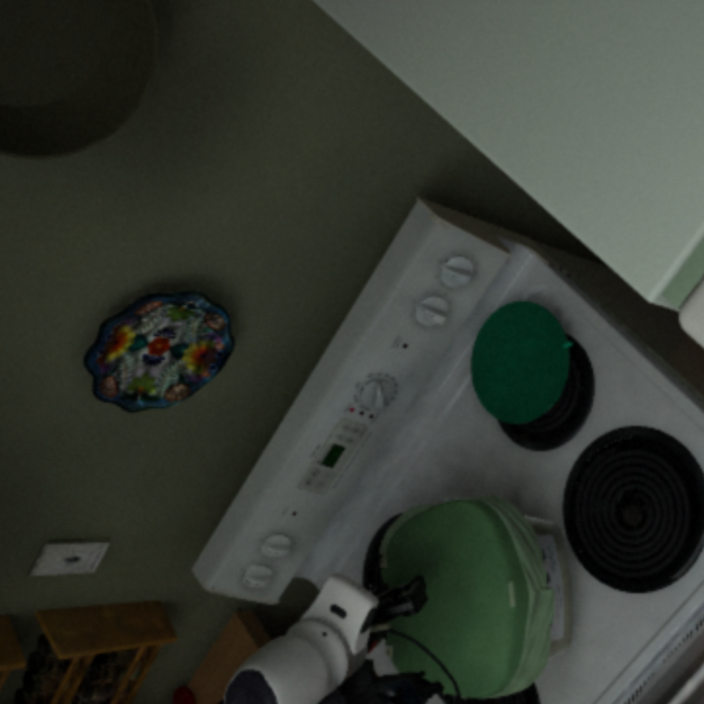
[request] What distance separates the green round burner cover from the camera? Reply in plain English.
[reply] The camera is 155 centimeters from the green round burner cover.
[request] What distance separates the wall plate from the camera? Reply in plain English.
[reply] The camera is 137 centimeters from the wall plate.
[request] What distance separates the large drip pan at x=687, y=465 from the camera? Reply in plain English.
[reply] The camera is 140 centimeters from the large drip pan at x=687, y=465.
[request] What distance separates the small drip pan at x=561, y=438 from the camera? Reply in plain English.
[reply] The camera is 153 centimeters from the small drip pan at x=561, y=438.
